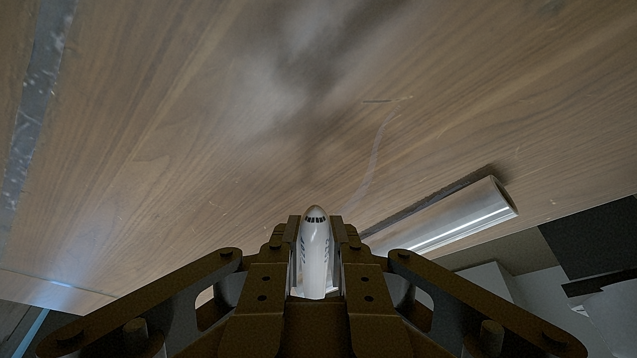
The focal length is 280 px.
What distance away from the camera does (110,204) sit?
327 millimetres

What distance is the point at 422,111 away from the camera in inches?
8.75

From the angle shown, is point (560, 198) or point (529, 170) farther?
point (560, 198)

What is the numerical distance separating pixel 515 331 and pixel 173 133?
0.862ft

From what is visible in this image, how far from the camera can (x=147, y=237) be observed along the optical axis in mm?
383

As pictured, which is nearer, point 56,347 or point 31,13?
point 56,347

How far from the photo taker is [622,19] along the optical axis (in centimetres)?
17.0

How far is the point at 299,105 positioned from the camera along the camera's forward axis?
8.70 inches

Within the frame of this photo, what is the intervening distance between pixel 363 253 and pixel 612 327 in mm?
575

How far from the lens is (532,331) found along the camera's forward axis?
0.228ft

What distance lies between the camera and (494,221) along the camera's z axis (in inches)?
10.11

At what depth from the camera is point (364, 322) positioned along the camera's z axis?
0.061 meters

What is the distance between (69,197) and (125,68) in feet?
0.699

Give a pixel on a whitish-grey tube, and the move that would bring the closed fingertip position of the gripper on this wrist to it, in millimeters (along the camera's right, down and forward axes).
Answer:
[407,171], offset (82, -38, 97)

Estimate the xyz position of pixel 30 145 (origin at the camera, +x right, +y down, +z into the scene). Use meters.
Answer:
(-0.272, -0.032, 0.260)

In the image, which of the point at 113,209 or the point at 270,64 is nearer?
the point at 270,64

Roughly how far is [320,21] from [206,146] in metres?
0.150

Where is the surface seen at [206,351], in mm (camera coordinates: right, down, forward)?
(-26, 40, 63)
